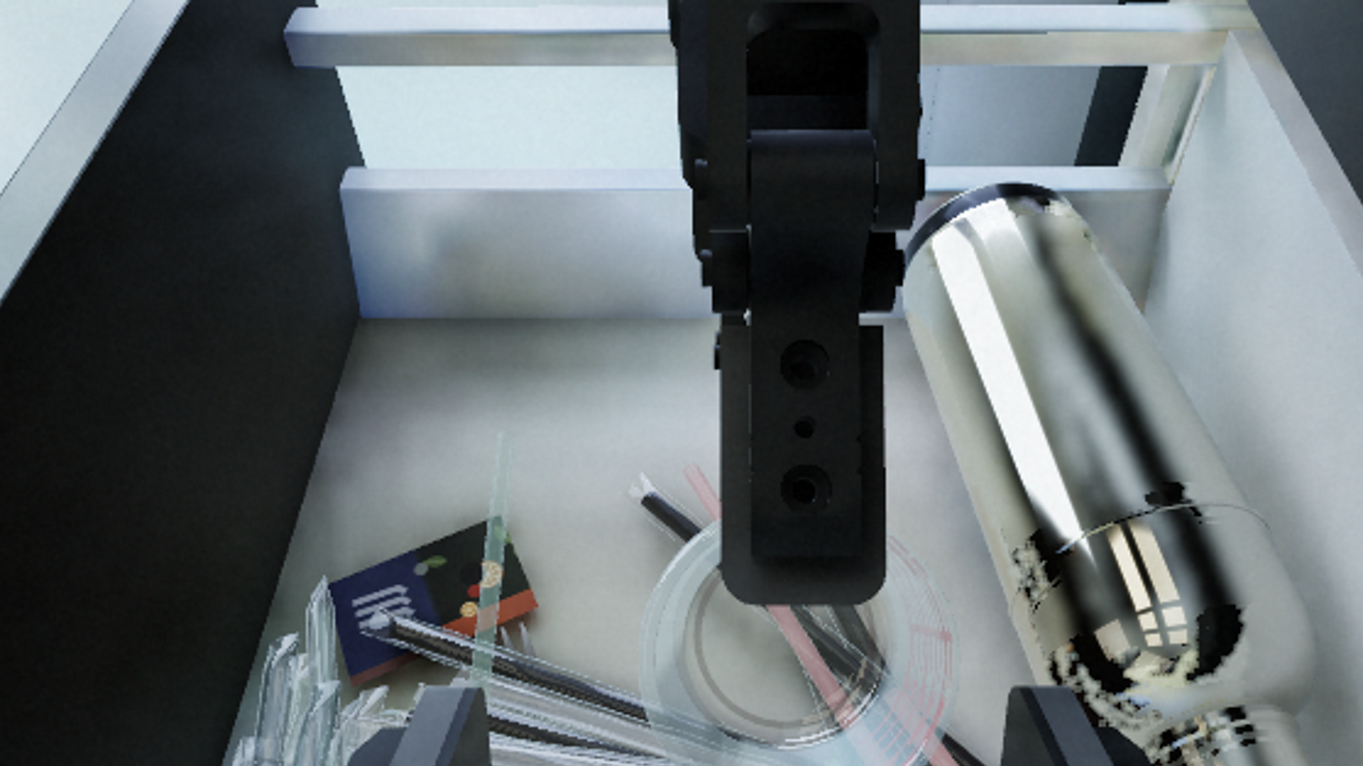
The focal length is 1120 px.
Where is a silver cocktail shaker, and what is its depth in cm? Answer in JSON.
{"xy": [999, 316], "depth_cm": 34.7}
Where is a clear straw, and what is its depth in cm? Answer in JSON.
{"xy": [311, 747], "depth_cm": 30.4}
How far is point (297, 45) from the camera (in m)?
0.38
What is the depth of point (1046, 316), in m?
0.34
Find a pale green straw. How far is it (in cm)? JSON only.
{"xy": [478, 669], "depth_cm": 32.6}
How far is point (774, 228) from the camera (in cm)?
13.2
